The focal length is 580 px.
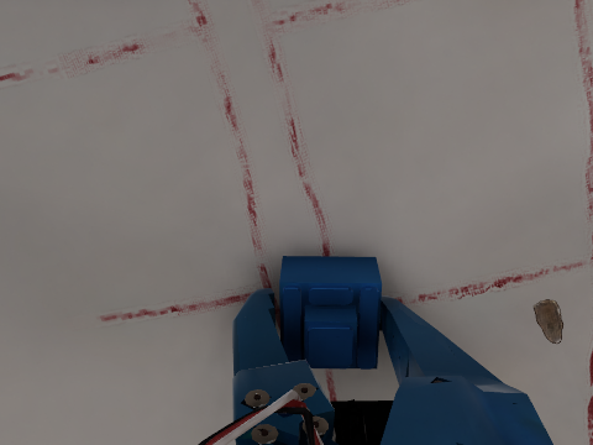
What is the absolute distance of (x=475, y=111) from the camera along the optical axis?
0.18 m

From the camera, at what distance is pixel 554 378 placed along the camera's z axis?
0.21 m

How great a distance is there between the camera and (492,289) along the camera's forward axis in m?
0.20

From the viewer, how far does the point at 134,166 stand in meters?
0.19

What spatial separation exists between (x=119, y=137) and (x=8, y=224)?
5.1 cm

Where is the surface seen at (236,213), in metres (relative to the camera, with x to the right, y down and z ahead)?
(-0.020, -0.003, 0.193)

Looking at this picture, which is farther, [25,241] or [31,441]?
[31,441]

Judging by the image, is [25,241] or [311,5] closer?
[311,5]

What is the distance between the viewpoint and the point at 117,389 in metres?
0.22

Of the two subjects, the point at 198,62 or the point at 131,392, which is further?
the point at 131,392

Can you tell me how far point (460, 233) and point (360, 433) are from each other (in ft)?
0.30

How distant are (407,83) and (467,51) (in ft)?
0.07

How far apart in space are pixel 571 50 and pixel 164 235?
0.459ft

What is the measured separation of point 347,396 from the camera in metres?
0.22

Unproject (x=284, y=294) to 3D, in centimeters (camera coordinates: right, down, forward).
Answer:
(-0.4, 2.2, 18.0)

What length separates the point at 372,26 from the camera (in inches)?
6.72

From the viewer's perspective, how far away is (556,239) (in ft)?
0.64
